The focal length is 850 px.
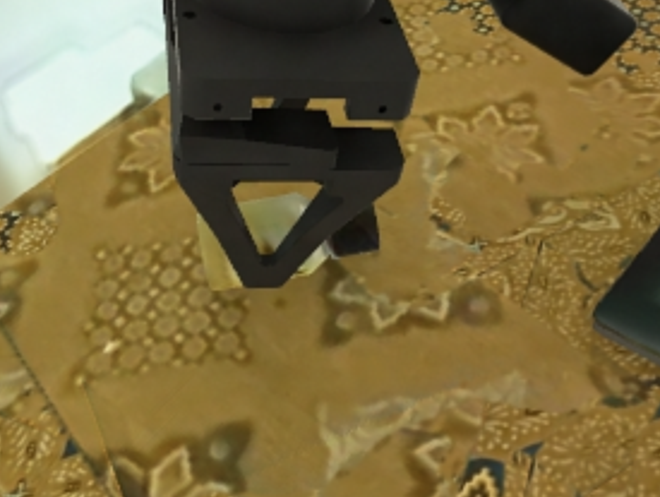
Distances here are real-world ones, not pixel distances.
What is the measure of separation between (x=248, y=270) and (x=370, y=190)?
0.199 ft

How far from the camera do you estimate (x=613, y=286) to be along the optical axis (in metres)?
0.320

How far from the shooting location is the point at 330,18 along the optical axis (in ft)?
0.777

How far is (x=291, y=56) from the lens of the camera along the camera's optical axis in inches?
8.98

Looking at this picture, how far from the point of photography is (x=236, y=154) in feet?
0.766

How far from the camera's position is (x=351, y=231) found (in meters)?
0.324

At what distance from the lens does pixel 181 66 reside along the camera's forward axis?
0.714ft

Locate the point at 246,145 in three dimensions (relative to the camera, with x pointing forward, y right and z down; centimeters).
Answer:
(23.2, -2.3, -2.8)

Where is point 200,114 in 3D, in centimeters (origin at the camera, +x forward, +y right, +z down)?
(22.3, -3.5, -3.6)

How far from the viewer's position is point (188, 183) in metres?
0.238

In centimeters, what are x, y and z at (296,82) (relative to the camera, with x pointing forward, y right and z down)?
(22.1, -0.9, -4.3)

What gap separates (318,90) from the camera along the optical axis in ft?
0.735

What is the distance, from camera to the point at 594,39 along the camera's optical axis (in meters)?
0.265
